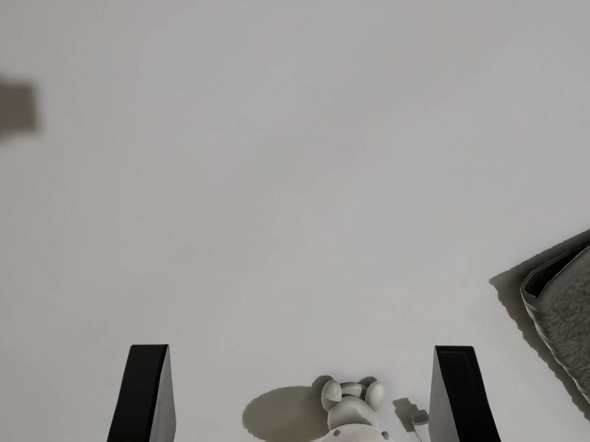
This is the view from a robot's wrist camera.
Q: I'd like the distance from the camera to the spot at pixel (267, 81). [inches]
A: Approximately 12.3 inches.
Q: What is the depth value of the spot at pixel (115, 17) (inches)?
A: Approximately 11.6 inches.
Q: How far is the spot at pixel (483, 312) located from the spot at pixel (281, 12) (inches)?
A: Approximately 7.0 inches.
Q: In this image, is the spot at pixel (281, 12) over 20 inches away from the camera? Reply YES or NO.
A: NO.
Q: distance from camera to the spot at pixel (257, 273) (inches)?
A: Approximately 14.5 inches.
